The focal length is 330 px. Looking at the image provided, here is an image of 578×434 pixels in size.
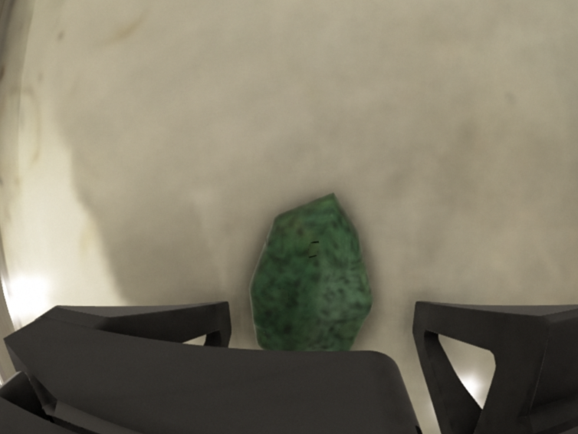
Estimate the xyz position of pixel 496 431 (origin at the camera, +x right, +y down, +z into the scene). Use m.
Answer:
(0.046, 0.050, 0.053)

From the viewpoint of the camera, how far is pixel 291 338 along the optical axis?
0.410ft

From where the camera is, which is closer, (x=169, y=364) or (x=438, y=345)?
(x=169, y=364)

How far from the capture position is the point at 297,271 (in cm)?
12.1

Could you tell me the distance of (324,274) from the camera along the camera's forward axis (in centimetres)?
12.1

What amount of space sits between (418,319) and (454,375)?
0.027m

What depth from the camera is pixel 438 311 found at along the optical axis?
0.307 ft

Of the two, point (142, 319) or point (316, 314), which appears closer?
point (142, 319)

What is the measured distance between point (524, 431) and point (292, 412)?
0.167 feet

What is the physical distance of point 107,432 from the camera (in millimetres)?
28

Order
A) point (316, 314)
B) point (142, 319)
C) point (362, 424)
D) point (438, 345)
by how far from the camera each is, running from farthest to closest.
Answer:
point (316, 314)
point (438, 345)
point (142, 319)
point (362, 424)

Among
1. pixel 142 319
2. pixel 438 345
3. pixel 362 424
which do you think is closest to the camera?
pixel 362 424

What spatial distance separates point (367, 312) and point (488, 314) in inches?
2.42

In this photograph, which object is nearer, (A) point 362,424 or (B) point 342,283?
(A) point 362,424

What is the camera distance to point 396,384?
3.7 centimetres

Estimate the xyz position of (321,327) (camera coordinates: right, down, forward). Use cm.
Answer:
(1.2, 4.4, 12.3)

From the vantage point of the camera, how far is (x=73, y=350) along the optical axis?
4.4 centimetres

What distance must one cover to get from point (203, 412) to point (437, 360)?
0.300 ft

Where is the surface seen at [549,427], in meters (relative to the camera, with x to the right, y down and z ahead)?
(0.050, 0.042, 0.040)

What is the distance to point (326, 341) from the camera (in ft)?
0.409

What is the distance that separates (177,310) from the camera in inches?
3.19

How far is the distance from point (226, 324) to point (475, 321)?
3.49 inches
